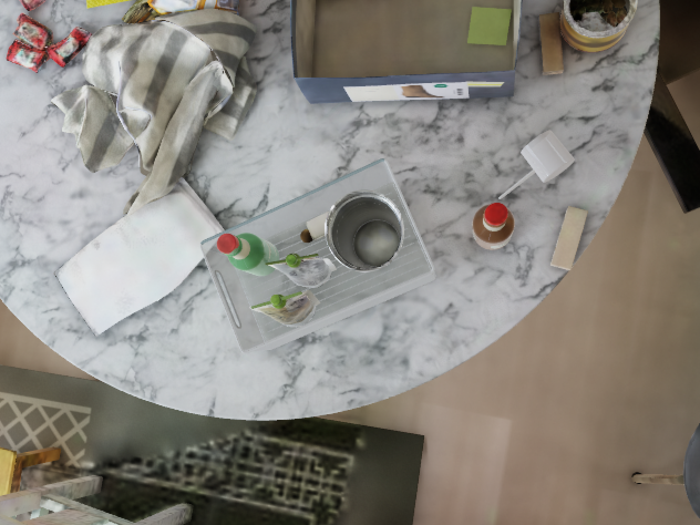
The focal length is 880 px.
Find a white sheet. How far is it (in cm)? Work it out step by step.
Location: (119, 254)
Endpoints: (75, 308), (208, 208)
Size in pixels = √((208 − 75)² + (308 − 208)²) = 166 px
True size ≈ 23.6 cm
Distance from the camera = focal length × true size ÷ size in pixels = 880 × 23.6 ÷ 166 = 125.1 cm
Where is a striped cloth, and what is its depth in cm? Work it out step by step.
Location: (166, 125)
Endpoints: (80, 154), (244, 18)
Size in pixels = √((244 − 80)² + (154 − 18)²) = 213 px
True size ≈ 29.4 cm
Distance from the camera = focal length × true size ÷ size in pixels = 880 × 29.4 ÷ 213 = 121.5 cm
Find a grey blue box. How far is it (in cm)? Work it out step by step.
Location: (382, 41)
Endpoints: (290, 28), (520, 28)
Size in pixels = 520 − 290 = 230 px
True size ≈ 30.1 cm
Distance from the camera = focal length × true size ÷ size in pixels = 880 × 30.1 ÷ 230 = 115.2 cm
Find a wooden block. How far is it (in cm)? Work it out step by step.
Location: (569, 232)
Endpoints: (560, 267), (578, 208)
Size in pixels = √((578 − 560)² + (267 − 208)²) = 62 px
True size ≈ 7.7 cm
Distance from the camera = focal length × true size ÷ size in pixels = 880 × 7.7 ÷ 62 = 109.3 cm
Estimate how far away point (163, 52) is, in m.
1.205
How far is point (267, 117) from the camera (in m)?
1.218
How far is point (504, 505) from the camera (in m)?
1.812
